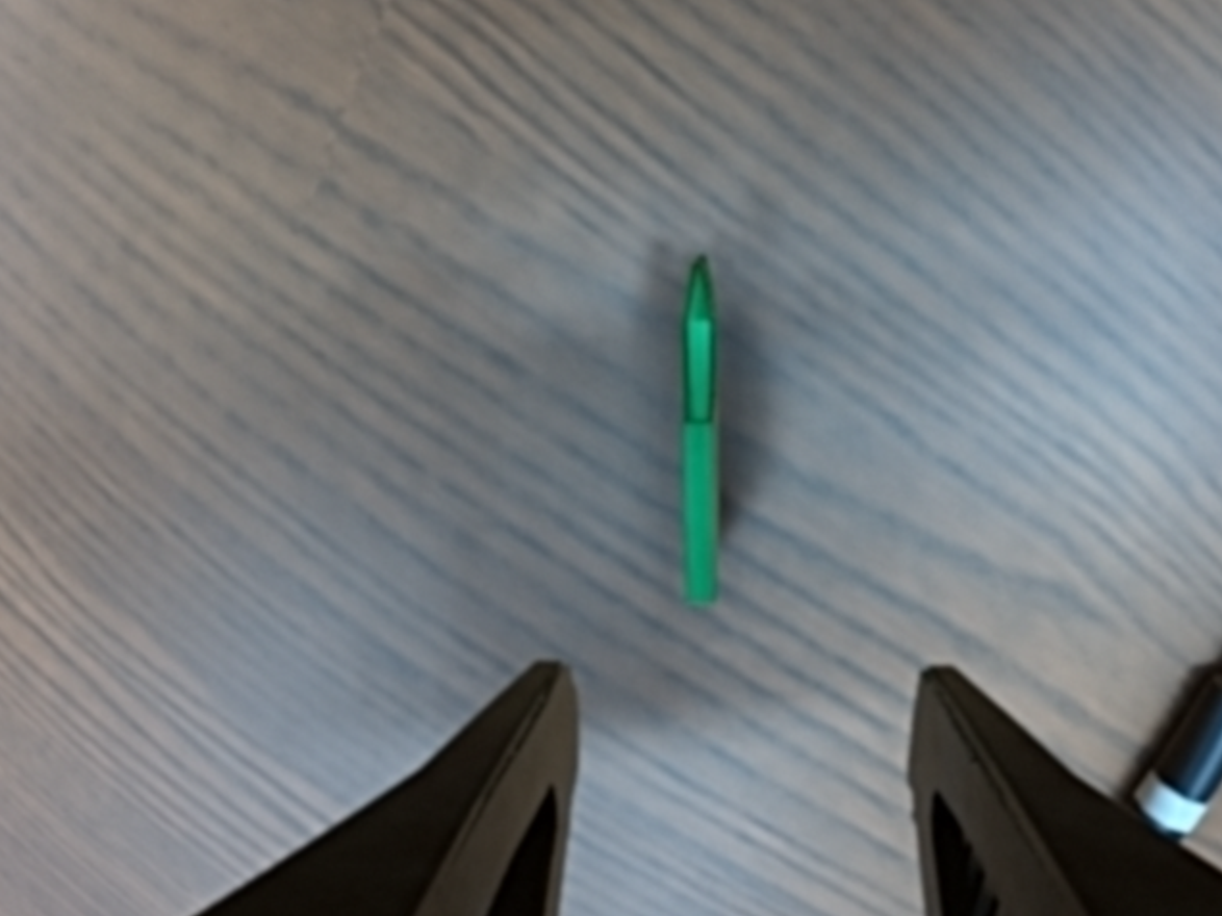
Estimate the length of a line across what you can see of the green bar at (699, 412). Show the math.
Actual span ≈ 4.8 cm
Edges: (697, 255), (702, 604)
Span in the image = sqrt((702 - 697)^2 + (604 - 255)^2) = 349 px
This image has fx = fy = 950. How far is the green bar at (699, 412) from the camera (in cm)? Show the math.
Distance = focal length * actual span / span in the image = 950 * 4.8 / 349 = 13.1 cm
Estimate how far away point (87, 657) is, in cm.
15.5
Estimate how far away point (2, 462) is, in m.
0.147
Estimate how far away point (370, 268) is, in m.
0.142
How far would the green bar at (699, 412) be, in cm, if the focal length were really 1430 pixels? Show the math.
Distance = focal length * actual span / span in the image = 1430 * 4.8 / 349 = 19.7 cm
